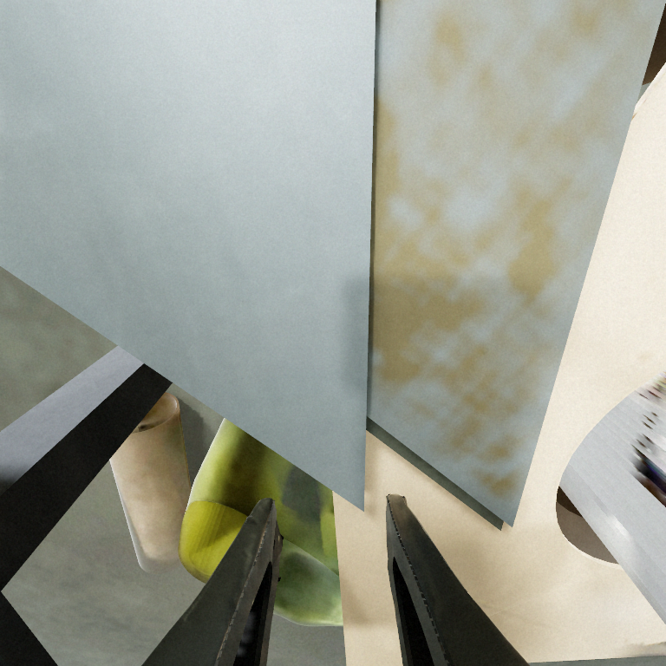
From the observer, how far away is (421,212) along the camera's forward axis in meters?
0.06

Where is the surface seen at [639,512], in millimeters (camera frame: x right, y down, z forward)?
(79, 46, 81)

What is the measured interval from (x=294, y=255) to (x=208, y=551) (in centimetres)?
63.1

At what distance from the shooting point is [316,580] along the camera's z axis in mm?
400

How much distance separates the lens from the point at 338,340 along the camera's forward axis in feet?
0.23

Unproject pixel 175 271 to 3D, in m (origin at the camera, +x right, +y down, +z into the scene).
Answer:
(-0.032, -0.013, 0.065)

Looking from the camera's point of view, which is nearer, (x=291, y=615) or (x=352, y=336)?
(x=352, y=336)

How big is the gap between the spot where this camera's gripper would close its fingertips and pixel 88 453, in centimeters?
21.2

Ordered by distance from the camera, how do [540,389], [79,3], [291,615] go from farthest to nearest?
[291,615], [540,389], [79,3]

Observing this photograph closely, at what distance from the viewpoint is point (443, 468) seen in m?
0.09

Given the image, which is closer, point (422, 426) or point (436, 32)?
point (436, 32)

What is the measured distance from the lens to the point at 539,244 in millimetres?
64

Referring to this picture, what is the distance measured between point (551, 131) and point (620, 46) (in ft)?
0.05

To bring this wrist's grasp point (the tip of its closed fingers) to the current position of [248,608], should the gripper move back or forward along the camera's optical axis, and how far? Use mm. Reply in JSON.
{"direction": "back", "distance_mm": 29}

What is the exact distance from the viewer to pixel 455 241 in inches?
2.53

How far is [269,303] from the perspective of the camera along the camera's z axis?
0.07 m

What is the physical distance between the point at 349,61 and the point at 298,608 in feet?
1.73

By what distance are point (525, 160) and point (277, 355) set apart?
2.47 inches

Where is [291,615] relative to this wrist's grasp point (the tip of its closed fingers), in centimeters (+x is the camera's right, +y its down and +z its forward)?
(-5.3, 31.1, 31.2)

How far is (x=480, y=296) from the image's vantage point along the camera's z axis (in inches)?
2.72

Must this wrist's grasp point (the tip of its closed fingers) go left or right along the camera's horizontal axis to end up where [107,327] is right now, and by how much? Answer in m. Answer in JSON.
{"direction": "left", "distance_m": 0.050}

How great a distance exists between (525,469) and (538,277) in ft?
0.19

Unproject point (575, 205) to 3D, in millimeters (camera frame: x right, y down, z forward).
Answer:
(47, -25, 61)

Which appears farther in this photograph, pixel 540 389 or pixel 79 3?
pixel 540 389

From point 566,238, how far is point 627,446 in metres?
0.07

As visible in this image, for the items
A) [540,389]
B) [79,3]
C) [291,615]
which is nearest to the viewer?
[79,3]

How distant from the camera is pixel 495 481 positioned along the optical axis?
9.3 cm
